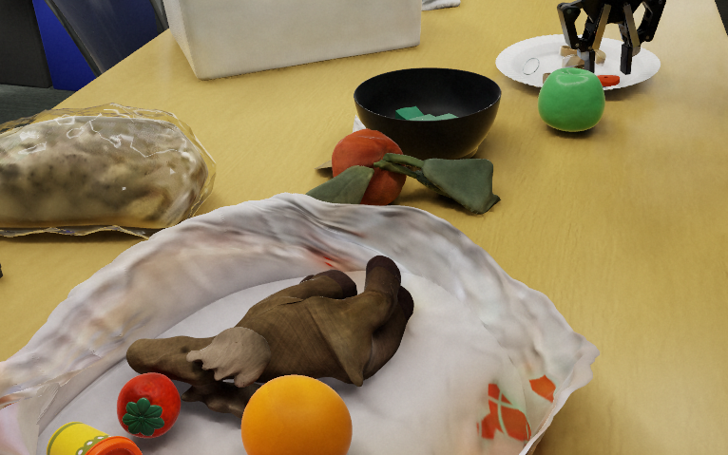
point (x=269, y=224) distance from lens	0.739 m
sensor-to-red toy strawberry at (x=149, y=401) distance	0.578 m
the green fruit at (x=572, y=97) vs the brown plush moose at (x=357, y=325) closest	the brown plush moose
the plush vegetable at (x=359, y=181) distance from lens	0.856 m
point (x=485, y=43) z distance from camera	1.351 m
